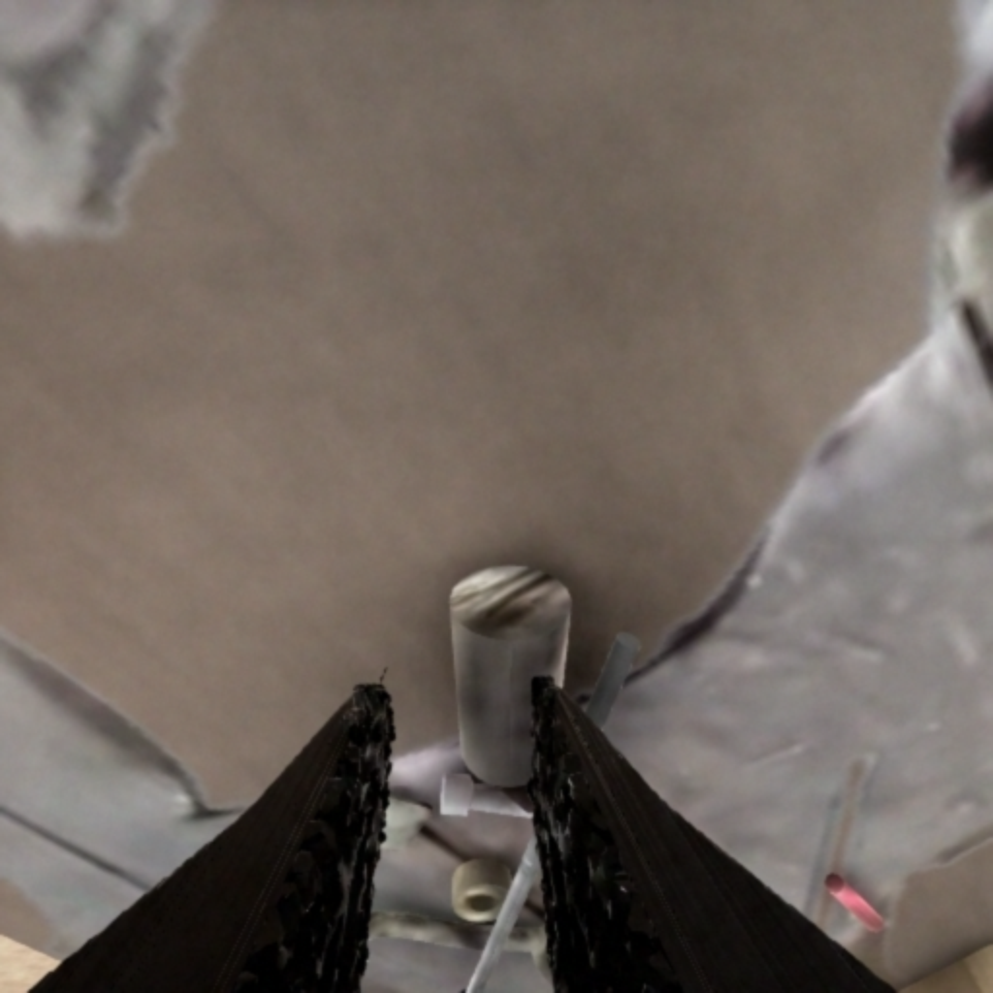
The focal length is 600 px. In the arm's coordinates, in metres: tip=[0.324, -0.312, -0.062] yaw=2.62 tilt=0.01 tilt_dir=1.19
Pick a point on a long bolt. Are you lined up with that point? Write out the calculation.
Long bolt: pixel (516, 891)
Spot straight below the gripper: (459, 689)
Gap right in the picture: about 0.014 m
Gap up in the picture: about -0.056 m
Picture right, in the arm's axes = (cos(yaw), sin(yaw)) = (cos(2.62), sin(2.62)) = (-0.867, 0.498)
Picture up, in the arm's axes = (-sin(yaw), cos(yaw)) = (-0.498, -0.867)
Move = gap right * picture right + gap up * picture up = 0.014 * (-0.867, 0.498) + (-0.056) * (-0.498, -0.867) = (0.016, 0.056) m
New position = tip + move = (0.324, -0.312) + (0.016, 0.056) = (0.340, -0.256) m
Length of the move = sqrt(0.016^2 + 0.056^2) = 0.058 m
Lined up (within 0.02 m)? 0.058 >= 0.02, so no
